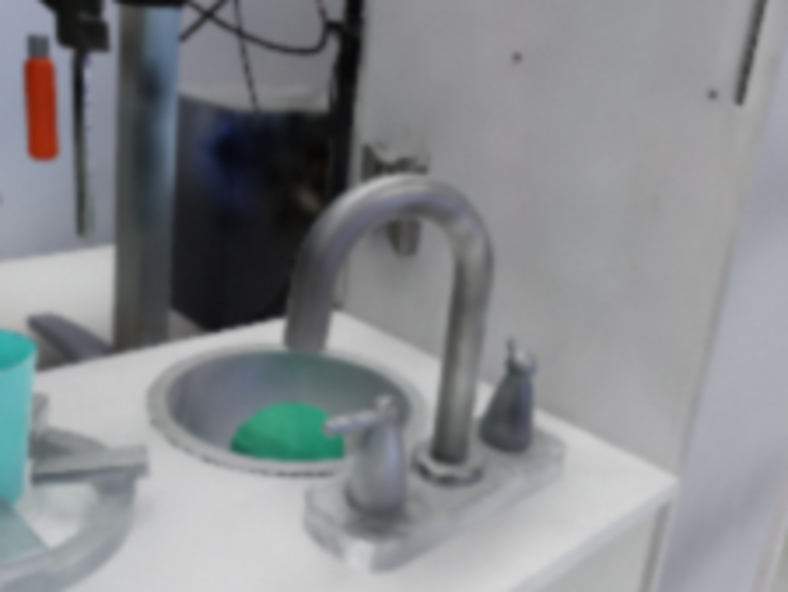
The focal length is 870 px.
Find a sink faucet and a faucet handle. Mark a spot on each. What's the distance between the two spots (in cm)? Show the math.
Sink faucet: pixel (334, 250), depth ≈ 36.2 cm
Faucet handle: pixel (509, 432), depth ≈ 46.5 cm
Gap in the image plane ≈ 12.5 cm
Depth gap = 46.5 − 36.2 = 10.3 cm
Total distance = √(gap in the image plane² + depth gap²) = √(12.5² + 10.3²) = 16.2 cm
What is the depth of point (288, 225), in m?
1.700
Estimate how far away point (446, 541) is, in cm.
40.9
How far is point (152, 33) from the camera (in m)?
1.262
